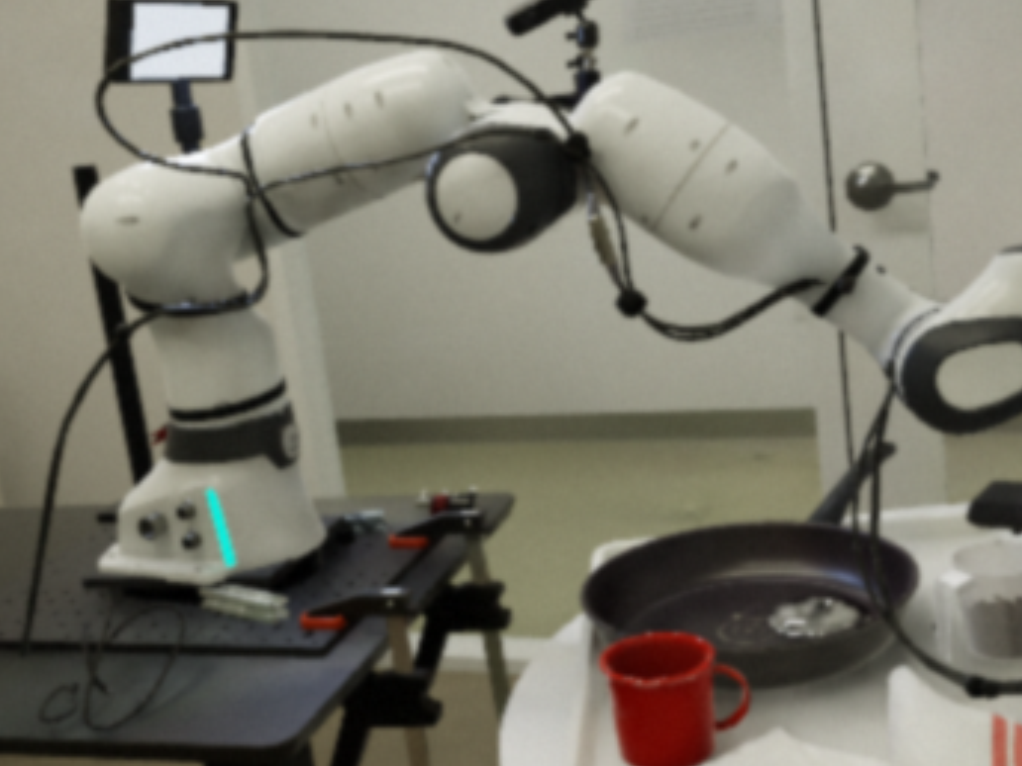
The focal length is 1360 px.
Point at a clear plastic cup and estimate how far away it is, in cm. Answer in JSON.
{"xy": [993, 583], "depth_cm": 113.4}
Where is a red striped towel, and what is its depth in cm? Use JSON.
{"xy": [940, 749], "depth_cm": 95.4}
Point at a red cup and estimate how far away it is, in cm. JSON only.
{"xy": [664, 690], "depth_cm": 103.1}
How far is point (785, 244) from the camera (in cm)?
109.1
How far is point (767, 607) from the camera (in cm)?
132.4
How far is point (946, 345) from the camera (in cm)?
102.4
